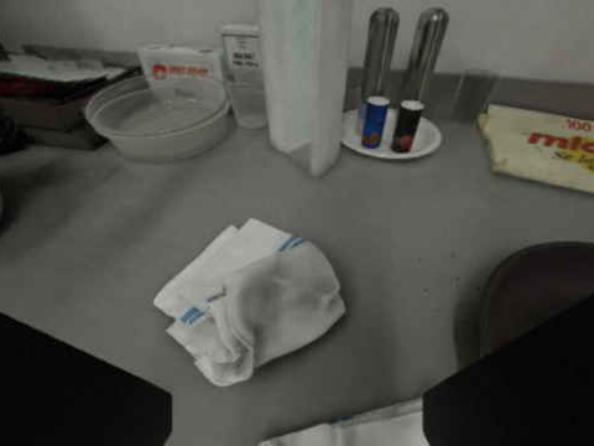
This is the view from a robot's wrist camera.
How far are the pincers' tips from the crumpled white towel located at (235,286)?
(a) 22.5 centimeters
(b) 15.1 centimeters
b
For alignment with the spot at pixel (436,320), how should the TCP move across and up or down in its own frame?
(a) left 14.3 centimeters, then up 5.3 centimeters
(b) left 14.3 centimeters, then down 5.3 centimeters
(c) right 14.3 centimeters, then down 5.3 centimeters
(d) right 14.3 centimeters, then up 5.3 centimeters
c
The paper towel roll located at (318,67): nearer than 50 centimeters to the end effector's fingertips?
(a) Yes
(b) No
a
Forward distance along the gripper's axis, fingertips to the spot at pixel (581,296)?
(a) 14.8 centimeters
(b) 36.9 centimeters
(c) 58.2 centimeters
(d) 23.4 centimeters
d
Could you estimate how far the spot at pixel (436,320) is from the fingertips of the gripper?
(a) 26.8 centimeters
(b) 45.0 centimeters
a
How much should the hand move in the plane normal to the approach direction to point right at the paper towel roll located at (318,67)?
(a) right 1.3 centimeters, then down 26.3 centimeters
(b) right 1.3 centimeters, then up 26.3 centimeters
b
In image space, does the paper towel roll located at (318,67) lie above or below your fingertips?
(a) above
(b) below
a
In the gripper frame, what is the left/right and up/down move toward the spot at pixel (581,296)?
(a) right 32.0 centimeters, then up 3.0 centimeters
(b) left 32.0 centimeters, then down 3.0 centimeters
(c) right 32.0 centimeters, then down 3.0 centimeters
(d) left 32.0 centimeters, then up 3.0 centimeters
c
